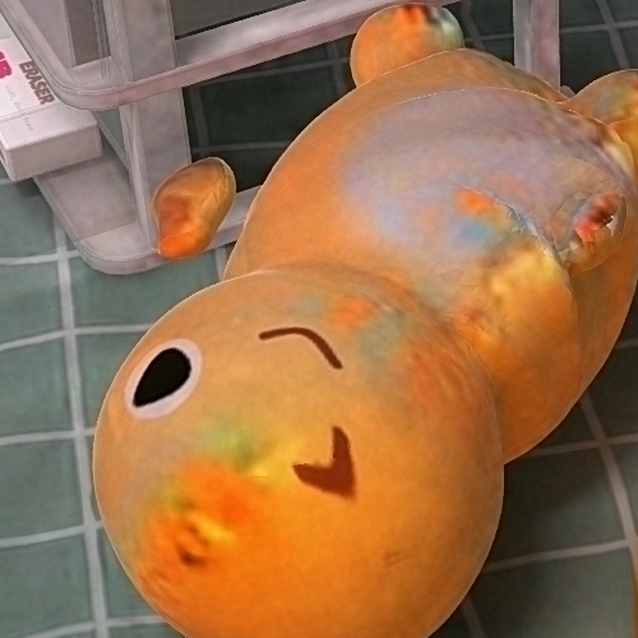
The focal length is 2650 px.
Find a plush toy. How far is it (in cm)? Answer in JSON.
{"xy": [241, 480], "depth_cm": 60.8}
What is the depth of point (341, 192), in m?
0.670
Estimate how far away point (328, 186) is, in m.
0.673
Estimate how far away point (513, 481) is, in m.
0.724
